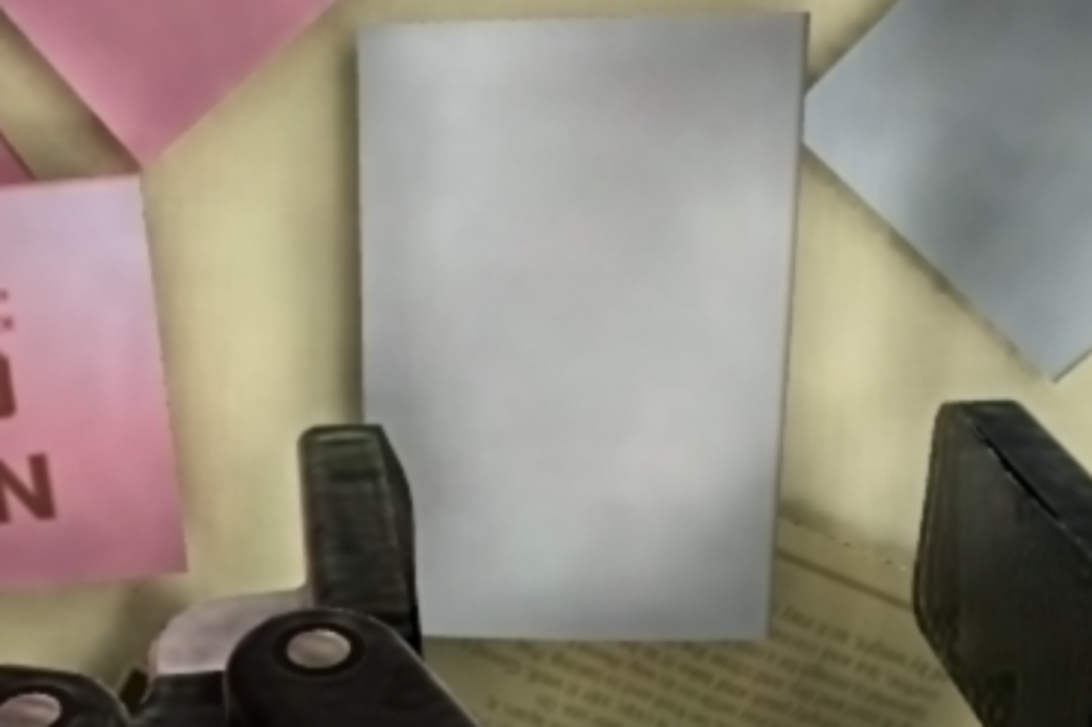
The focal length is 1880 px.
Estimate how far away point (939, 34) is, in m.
0.163
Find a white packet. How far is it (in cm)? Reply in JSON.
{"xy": [541, 425], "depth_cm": 17.5}
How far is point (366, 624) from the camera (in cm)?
12.3
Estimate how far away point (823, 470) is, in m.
0.183
